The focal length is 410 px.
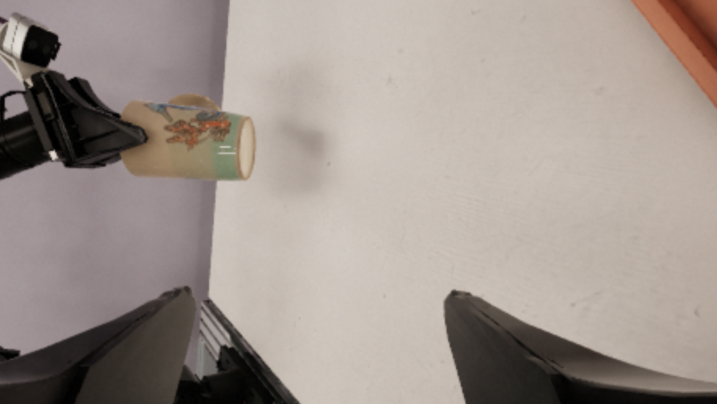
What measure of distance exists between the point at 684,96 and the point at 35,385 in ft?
1.071

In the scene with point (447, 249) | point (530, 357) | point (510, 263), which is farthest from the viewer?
point (447, 249)

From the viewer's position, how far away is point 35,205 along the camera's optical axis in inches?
26.99

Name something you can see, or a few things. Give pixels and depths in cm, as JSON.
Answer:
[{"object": "cream mug", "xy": [175, 126], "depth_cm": 45.7}]

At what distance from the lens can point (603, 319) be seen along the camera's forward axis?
28.6cm

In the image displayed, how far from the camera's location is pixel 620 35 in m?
0.295

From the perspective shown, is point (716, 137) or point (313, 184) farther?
point (313, 184)

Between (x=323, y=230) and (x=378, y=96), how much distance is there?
179 mm

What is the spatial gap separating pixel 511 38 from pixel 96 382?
1.184ft

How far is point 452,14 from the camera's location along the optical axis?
0.399 metres

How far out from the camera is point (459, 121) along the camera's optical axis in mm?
385

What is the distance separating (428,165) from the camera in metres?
0.409

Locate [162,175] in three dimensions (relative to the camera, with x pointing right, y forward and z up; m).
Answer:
(-0.238, 0.482, 0.030)

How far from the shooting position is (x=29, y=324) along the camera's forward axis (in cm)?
70.7

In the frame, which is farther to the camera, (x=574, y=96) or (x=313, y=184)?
(x=313, y=184)

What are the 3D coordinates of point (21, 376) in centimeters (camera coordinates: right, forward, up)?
(-6.3, 6.7, -3.2)

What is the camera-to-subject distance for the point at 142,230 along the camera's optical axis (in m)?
0.807

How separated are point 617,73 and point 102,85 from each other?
0.766m
